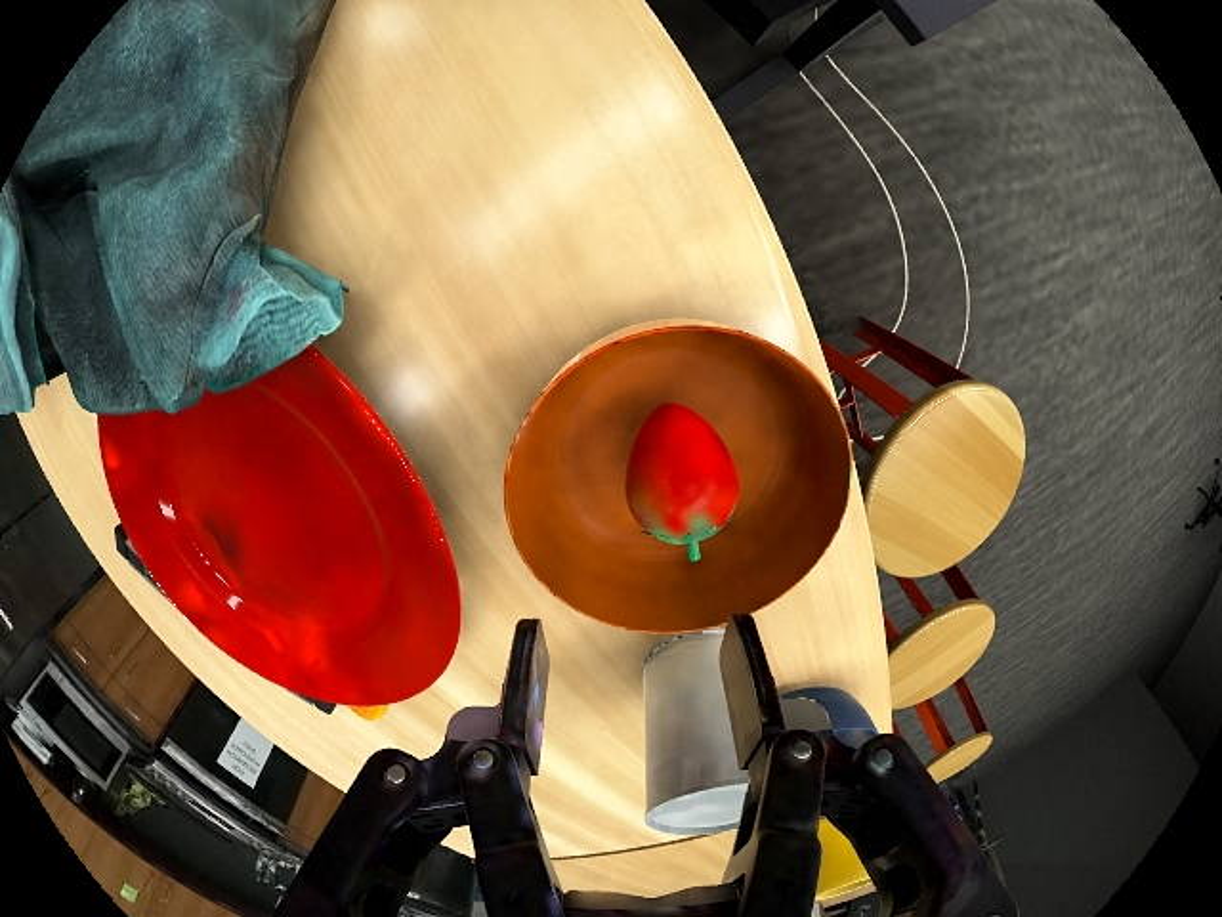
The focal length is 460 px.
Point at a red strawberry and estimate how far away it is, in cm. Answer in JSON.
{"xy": [678, 451], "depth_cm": 14.4}
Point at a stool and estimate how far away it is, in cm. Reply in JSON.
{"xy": [974, 449], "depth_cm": 53.1}
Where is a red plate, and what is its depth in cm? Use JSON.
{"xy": [241, 533], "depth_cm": 20.7}
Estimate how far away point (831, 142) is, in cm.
86.5
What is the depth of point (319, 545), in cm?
20.8
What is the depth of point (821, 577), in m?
0.222
